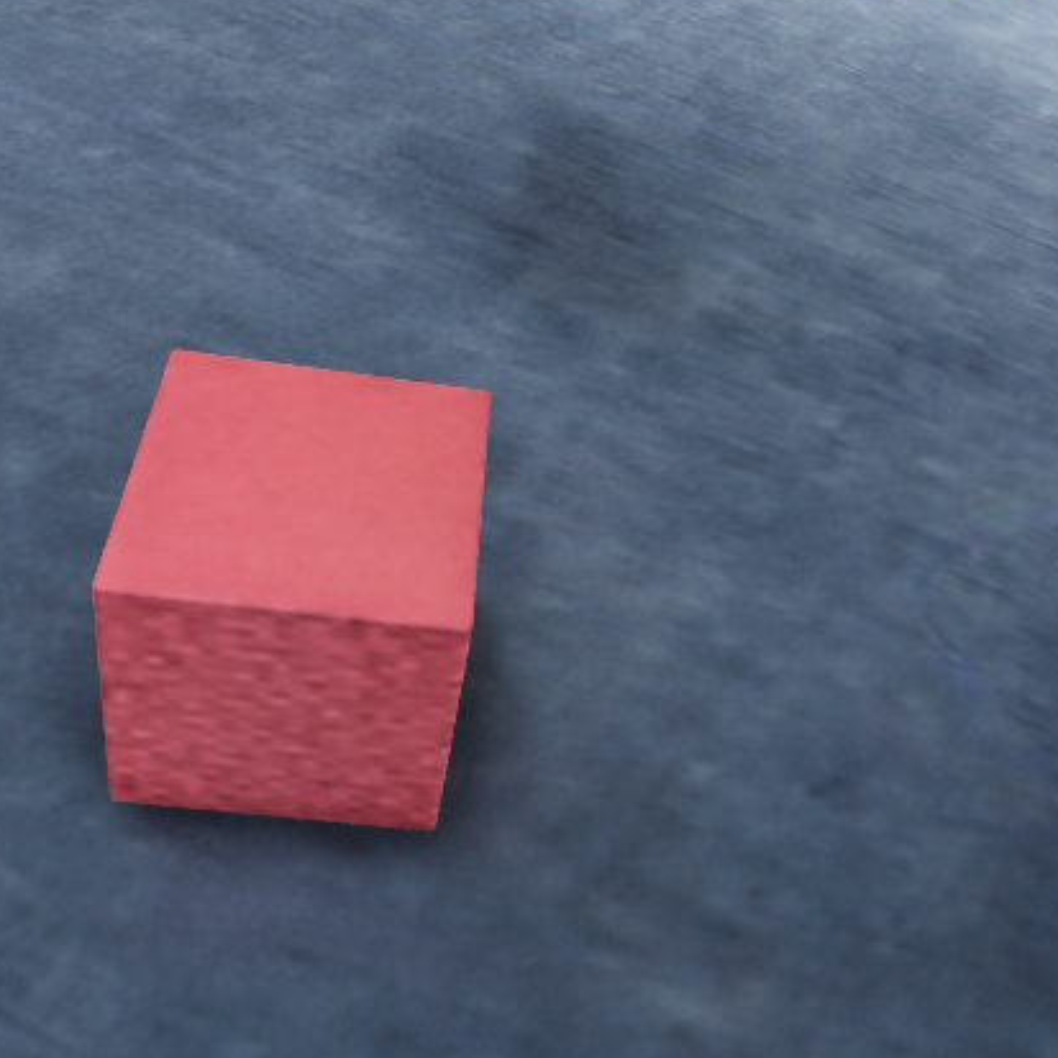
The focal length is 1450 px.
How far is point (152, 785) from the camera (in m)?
0.152
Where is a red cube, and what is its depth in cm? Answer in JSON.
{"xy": [226, 621], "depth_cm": 13.4}
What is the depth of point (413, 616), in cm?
13.5
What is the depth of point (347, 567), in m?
0.138
